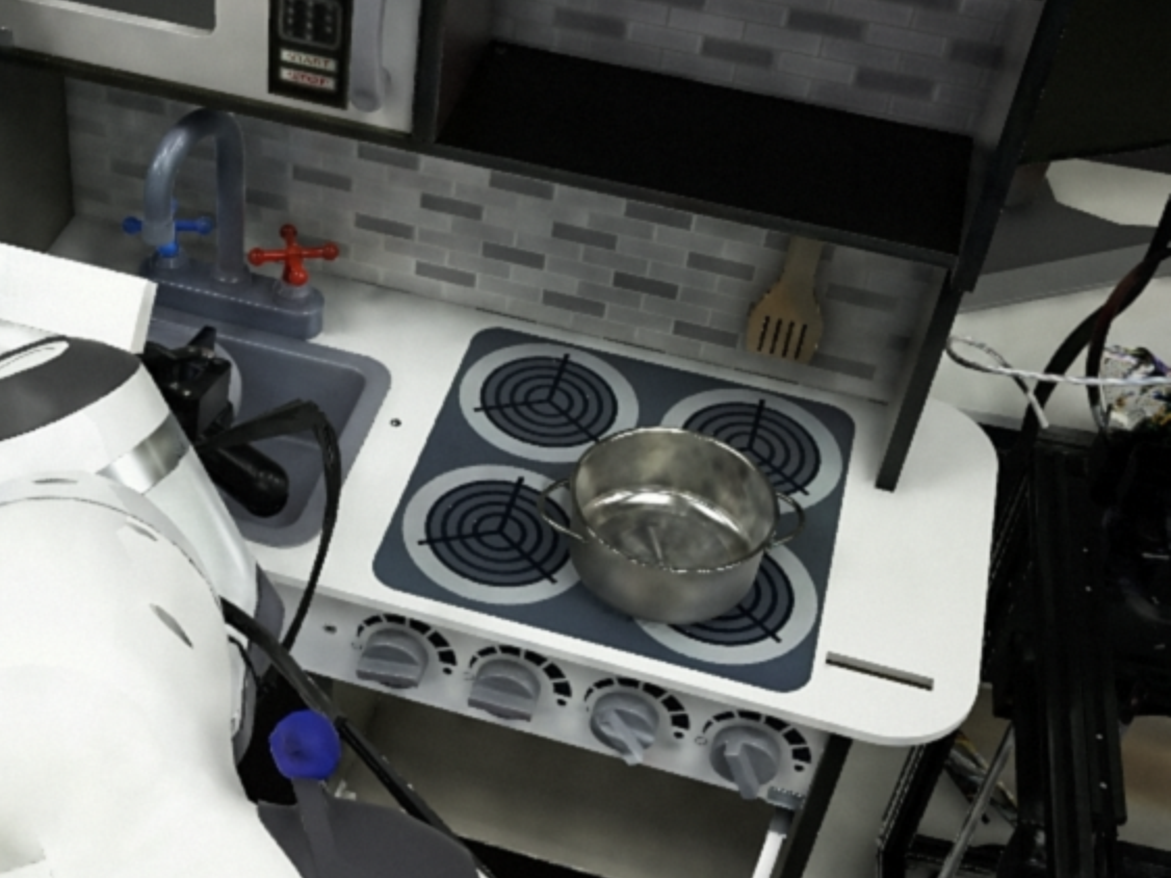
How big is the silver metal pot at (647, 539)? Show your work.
Actual size ≈ 12.5 cm
Edge pixels: (589, 447), (744, 595)
Apparent size = √((744 − 589)² + (595 − 447)²) = 214 px
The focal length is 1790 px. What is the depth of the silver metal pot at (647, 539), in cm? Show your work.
Distance = focal length × actual size / apparent size = 1790 × 12.5 / 214 = 104.6 cm
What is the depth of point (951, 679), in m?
1.01
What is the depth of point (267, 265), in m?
1.27
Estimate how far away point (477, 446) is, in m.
1.14
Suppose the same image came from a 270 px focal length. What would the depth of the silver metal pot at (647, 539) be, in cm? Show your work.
Distance = focal length × actual size / apparent size = 270 × 12.5 / 214 = 15.8 cm
